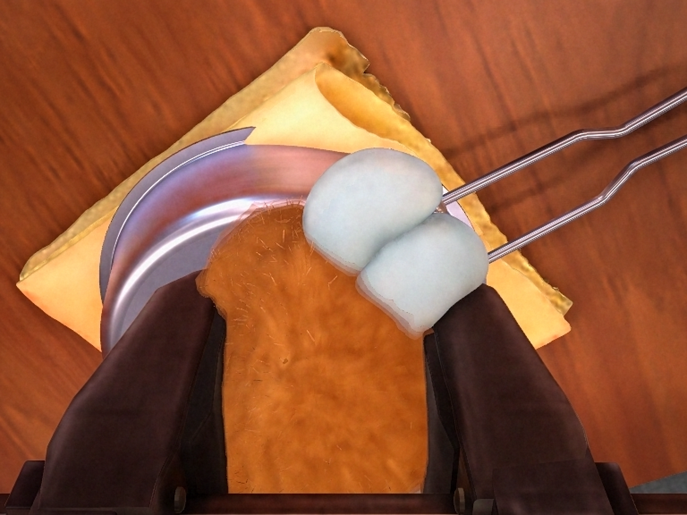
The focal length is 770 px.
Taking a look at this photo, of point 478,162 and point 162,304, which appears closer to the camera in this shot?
point 162,304

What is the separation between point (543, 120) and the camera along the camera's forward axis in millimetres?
181

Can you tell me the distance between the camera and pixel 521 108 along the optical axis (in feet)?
0.59

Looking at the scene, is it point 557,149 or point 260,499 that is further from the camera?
point 557,149

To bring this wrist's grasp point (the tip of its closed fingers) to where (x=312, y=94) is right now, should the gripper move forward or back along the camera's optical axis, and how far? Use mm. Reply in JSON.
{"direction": "forward", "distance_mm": 42}

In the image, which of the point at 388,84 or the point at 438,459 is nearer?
the point at 438,459

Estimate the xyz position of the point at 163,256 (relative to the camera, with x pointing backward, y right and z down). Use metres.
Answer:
(-0.160, -0.038, 0.000)

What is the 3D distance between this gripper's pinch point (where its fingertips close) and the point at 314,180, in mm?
44

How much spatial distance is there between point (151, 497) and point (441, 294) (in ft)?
0.15

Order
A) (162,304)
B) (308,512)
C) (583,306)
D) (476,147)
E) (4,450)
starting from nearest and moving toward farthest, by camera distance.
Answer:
(308,512) → (162,304) → (476,147) → (583,306) → (4,450)

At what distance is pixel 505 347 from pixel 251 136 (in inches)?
3.60

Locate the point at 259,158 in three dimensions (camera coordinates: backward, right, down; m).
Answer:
(-0.167, -0.018, -0.022)

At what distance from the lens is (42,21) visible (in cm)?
16.7

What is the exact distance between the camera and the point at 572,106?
0.18 meters

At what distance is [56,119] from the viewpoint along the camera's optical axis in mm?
179

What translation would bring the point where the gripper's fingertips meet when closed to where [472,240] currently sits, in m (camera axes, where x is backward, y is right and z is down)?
(0.015, 0.022, -0.014)

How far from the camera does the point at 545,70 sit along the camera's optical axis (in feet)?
0.57

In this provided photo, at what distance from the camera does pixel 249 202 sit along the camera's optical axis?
155 millimetres

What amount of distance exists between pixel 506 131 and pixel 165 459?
125 mm

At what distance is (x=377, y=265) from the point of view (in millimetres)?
106

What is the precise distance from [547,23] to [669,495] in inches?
4.38

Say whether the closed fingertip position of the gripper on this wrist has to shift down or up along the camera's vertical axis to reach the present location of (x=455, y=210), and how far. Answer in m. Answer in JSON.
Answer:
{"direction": "up", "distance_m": 0.023}

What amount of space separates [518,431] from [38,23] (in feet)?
0.45

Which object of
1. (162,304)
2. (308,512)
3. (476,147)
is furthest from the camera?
(476,147)

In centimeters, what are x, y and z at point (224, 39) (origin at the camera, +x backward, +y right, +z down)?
(-17.0, -2.6, -4.8)

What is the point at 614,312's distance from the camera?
0.21 meters
